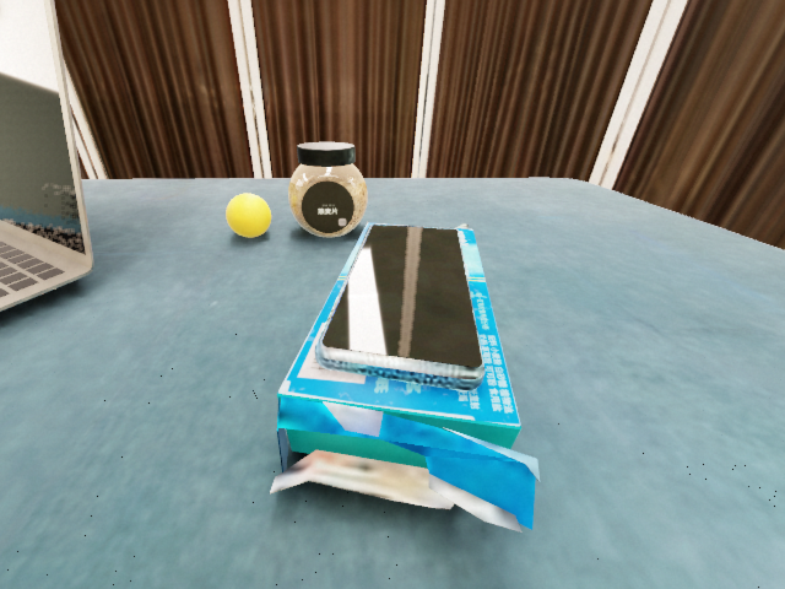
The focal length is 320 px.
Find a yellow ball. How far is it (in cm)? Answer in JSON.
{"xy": [248, 217], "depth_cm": 35.6}
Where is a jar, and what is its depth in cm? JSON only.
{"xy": [329, 207], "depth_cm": 36.1}
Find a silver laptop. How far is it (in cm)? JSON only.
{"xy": [23, 125], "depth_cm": 27.2}
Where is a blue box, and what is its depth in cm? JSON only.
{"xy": [442, 458], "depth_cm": 11.3}
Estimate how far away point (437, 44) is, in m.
0.875
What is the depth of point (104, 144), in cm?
92.6
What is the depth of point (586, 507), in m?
0.136
